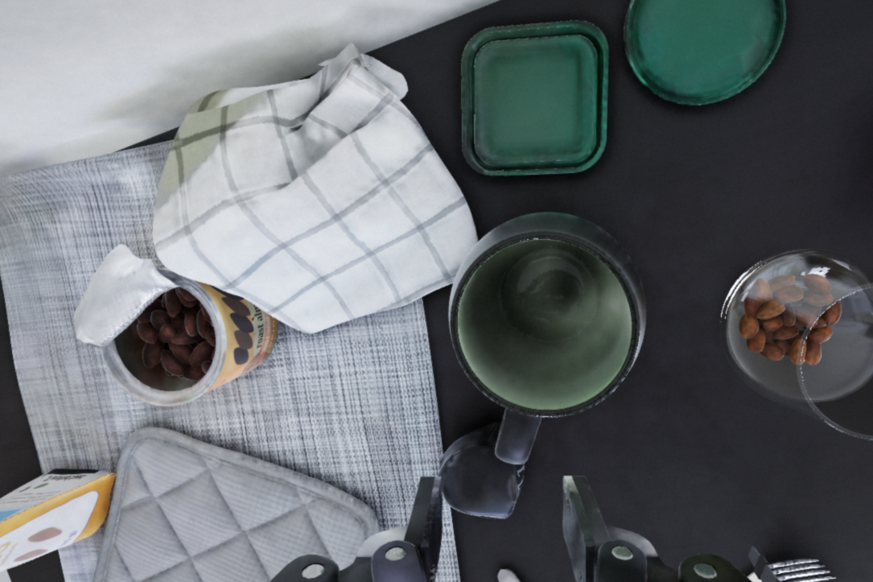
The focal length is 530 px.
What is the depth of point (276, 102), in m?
0.307
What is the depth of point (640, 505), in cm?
35.8
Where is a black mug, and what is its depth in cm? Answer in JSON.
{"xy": [540, 330], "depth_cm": 34.6}
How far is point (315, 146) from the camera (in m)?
0.316
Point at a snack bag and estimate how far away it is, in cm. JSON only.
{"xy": [54, 501], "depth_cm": 35.9}
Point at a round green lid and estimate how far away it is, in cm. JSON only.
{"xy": [713, 5], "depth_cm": 31.3}
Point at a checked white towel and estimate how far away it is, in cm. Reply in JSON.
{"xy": [272, 166], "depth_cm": 30.1}
